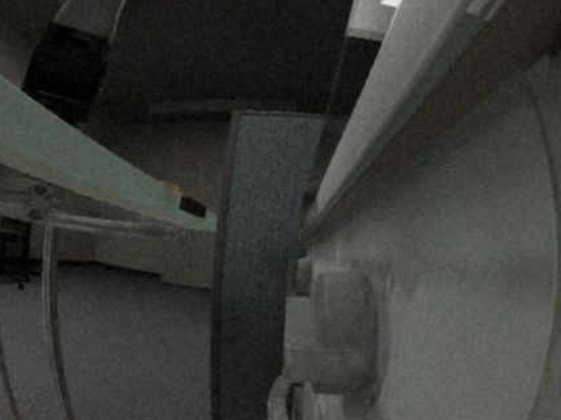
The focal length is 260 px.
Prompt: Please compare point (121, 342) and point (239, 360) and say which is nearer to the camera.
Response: Of point (121, 342) and point (239, 360), the one in front from the camera's view is point (239, 360).

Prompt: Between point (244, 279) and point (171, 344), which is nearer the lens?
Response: When point (171, 344) and point (244, 279) are compared by distance to the camera, the closer is point (244, 279).

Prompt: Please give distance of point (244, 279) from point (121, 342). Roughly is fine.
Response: Measured point to point, point (244, 279) and point (121, 342) are 128 centimeters apart.

